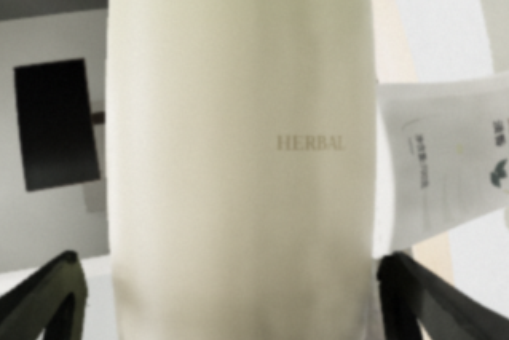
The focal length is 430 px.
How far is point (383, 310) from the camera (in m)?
0.116
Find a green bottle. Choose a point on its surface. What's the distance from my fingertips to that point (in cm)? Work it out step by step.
Where the fingertips would meet: at (234, 269), depth: about 12.0 cm
Green bottle: at (219, 248), depth: about 8.8 cm
Forward = object depth - fingertip depth = 8.8 - 12.0 = -3.2 cm
Right of the fingertips: about -0.4 cm
Down from the fingertips: about -1.2 cm
Straight-line distance = sqrt(forward^2 + right^2 + down^2) = sqrt((-3.2)^2 + (-0.4)^2 + (-1.2)^2) = 3.4 cm
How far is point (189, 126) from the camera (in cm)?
8.8
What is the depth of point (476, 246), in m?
0.398
